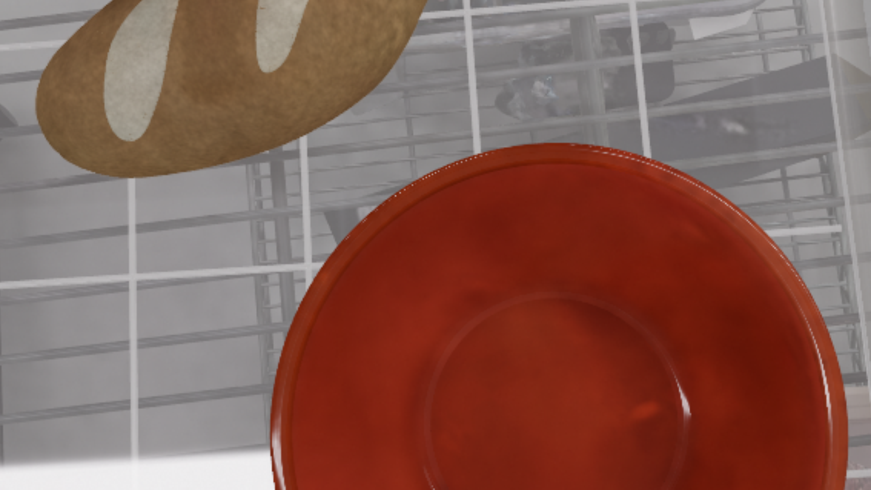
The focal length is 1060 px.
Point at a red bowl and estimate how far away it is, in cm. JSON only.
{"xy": [622, 433], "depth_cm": 34.3}
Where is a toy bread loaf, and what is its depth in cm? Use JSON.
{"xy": [274, 31], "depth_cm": 31.5}
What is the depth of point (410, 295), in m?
0.334
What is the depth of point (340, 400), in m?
0.320
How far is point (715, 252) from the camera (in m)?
0.316
